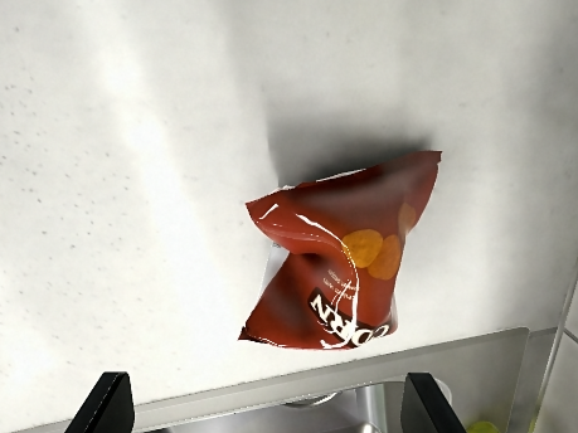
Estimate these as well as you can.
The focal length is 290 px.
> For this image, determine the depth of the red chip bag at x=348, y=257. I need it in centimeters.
16.8 cm
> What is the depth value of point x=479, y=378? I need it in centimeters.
34.3 cm
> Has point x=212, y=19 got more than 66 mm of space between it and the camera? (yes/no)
yes
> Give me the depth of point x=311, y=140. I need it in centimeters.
19.7 cm
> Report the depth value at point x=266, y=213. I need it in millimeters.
169 mm
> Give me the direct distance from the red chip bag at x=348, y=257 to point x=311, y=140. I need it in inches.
3.2 in
